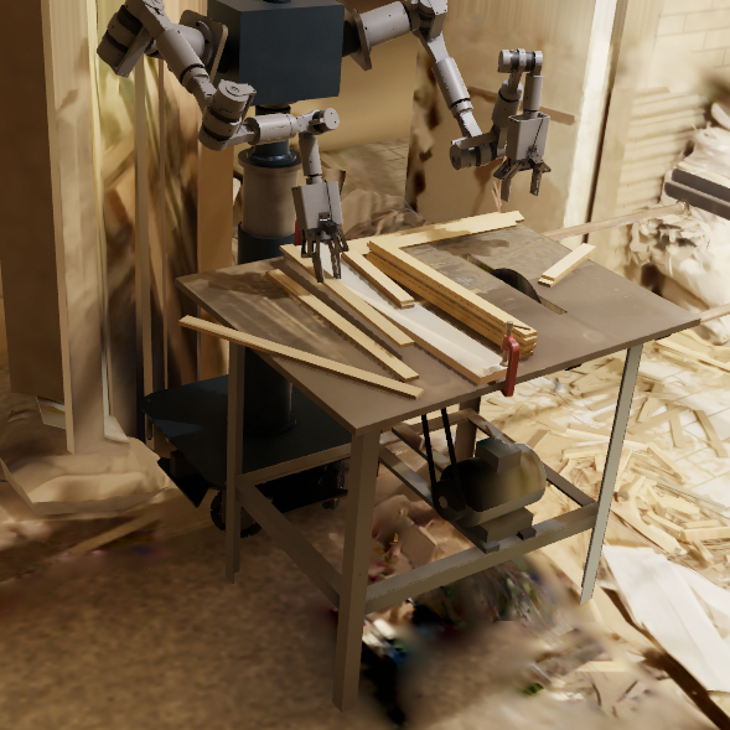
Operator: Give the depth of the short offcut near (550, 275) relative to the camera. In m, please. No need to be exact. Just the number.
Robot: 2.8
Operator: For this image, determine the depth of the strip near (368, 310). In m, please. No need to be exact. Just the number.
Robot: 2.5
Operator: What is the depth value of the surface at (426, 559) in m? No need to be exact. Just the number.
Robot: 3.1
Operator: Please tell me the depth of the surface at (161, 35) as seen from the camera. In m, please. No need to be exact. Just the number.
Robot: 2.4
